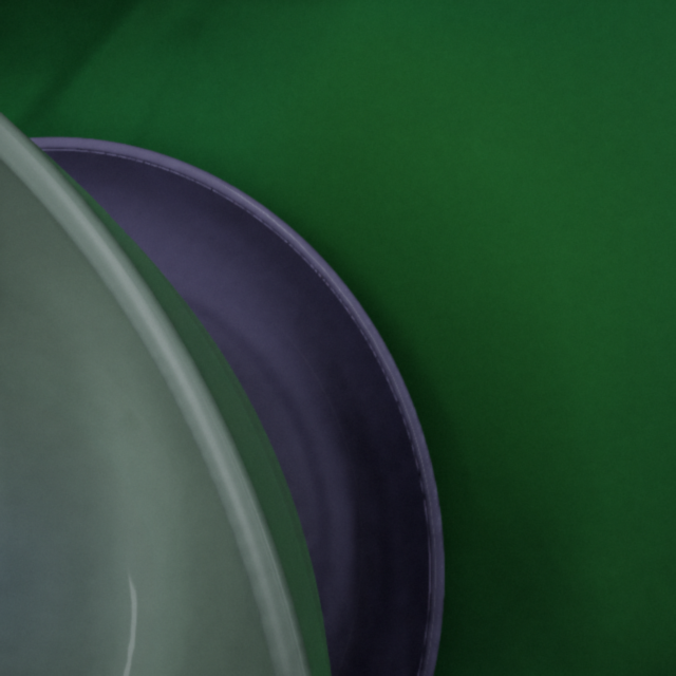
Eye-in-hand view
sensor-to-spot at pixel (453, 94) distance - 7.8 inches.
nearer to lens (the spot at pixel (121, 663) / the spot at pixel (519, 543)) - The spot at pixel (121, 663).
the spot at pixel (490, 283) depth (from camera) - 7.6 inches.
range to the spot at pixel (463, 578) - 7.6 inches.
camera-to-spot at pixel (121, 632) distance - 6.5 inches.
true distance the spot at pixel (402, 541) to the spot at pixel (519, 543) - 1.2 inches.
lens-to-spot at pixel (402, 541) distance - 7.1 inches.
